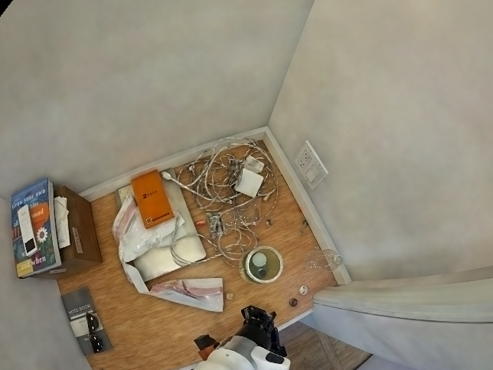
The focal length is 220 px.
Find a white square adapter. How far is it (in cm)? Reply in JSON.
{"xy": [244, 186], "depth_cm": 66.5}
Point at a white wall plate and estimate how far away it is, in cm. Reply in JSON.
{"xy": [304, 163], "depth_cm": 61.9}
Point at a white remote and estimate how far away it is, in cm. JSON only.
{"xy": [25, 225], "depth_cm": 32.0}
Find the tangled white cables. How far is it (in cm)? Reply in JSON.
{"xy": [164, 175], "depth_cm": 62.6}
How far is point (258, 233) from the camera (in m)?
0.671
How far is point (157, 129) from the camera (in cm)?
50.6
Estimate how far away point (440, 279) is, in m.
0.286
